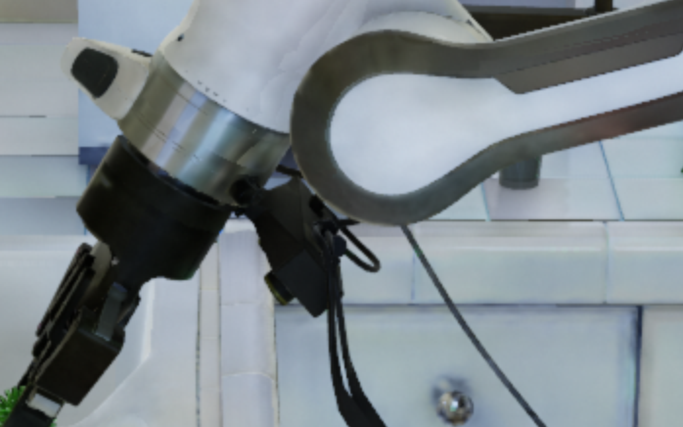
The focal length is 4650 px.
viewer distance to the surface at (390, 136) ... 2.34 m.
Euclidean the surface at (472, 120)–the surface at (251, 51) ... 0.15 m.
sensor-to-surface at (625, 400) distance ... 3.89 m.
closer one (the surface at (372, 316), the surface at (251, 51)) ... The surface at (251, 51).
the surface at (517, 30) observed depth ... 2.87 m.
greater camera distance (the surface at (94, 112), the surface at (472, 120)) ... The surface at (94, 112).
